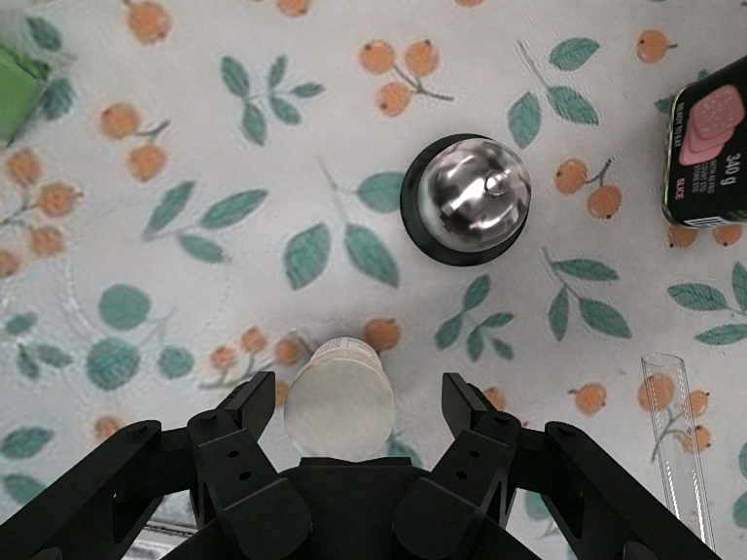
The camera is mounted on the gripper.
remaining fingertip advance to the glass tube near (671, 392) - 1.0 inches
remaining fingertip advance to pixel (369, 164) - 1.8 inches
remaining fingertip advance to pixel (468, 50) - 1.9 inches
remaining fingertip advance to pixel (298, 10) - 1.8 inches
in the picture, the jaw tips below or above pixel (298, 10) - below
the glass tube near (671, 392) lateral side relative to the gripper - right
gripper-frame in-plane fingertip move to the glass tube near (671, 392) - 7.9 inches to the right, then 0.8 inches down
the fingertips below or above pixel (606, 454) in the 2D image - above
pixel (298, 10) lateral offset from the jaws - 1.5 inches to the left
